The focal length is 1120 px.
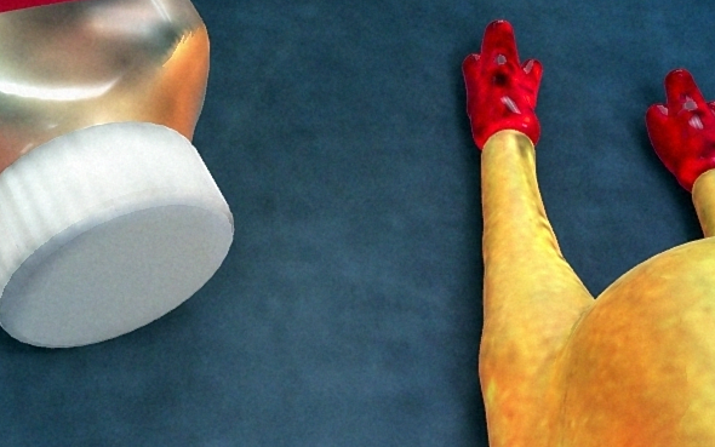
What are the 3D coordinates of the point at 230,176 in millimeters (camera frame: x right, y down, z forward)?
(-26, -10, 229)

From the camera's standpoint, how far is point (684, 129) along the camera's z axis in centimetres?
25.6

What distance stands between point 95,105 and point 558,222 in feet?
0.360

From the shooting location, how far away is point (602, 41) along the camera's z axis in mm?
286

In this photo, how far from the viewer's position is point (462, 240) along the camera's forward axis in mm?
235

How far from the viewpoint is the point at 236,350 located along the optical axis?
0.205 meters

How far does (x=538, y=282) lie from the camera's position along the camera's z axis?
0.207m

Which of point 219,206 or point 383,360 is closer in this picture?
point 219,206

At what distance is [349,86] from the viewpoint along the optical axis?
0.253 metres

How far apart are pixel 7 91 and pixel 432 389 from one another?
0.304 ft

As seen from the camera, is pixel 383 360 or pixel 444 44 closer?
pixel 383 360

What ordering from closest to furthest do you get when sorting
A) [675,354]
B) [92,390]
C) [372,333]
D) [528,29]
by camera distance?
[675,354], [92,390], [372,333], [528,29]

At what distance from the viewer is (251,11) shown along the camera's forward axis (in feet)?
0.851

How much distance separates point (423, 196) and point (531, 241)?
0.030 metres

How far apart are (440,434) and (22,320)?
0.077 metres

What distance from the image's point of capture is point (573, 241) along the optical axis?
24.2 cm

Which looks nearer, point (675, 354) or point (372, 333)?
point (675, 354)

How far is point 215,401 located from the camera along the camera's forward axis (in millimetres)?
198

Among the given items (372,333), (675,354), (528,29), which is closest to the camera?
(675,354)

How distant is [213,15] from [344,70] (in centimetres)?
3.2

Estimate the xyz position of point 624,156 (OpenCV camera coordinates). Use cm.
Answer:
(6.3, -1.6, 26.3)

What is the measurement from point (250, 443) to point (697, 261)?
82 mm

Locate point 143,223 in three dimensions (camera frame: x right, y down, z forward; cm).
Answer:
(-3.3, 0.0, 17.4)
